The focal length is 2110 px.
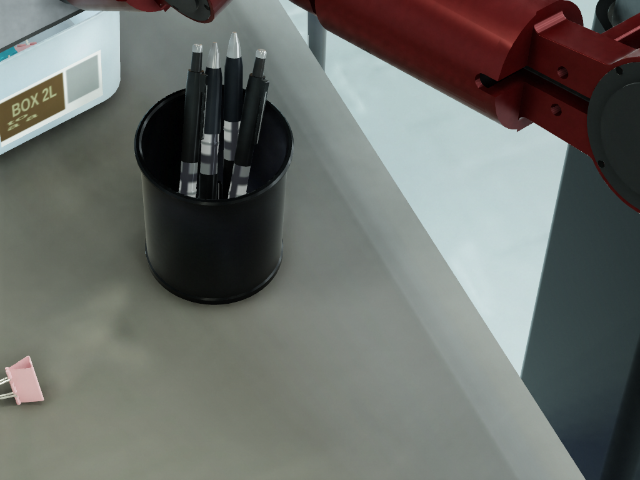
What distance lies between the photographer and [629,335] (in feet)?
4.742

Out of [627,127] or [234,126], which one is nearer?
[627,127]

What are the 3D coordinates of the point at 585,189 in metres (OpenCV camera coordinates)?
(0.184, -0.035, 1.457)

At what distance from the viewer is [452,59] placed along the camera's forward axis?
37.26 inches

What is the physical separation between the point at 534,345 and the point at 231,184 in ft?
1.628

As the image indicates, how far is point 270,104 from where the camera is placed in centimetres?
119.5

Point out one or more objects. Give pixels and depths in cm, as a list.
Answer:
- black pen (211,162): 120.3 cm

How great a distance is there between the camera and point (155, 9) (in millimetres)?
1074

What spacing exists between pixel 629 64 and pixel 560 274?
0.650m

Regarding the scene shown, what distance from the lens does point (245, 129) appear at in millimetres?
1193

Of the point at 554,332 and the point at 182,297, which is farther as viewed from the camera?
the point at 554,332

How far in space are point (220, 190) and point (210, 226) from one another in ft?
0.168

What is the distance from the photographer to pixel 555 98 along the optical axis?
3.090 ft

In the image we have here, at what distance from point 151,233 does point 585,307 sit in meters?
0.422

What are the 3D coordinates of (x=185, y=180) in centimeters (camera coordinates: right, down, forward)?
(-7.7, -3.4, 120.6)

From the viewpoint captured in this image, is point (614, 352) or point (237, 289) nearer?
point (237, 289)

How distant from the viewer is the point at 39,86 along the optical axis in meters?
1.266

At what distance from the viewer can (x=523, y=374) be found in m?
1.680
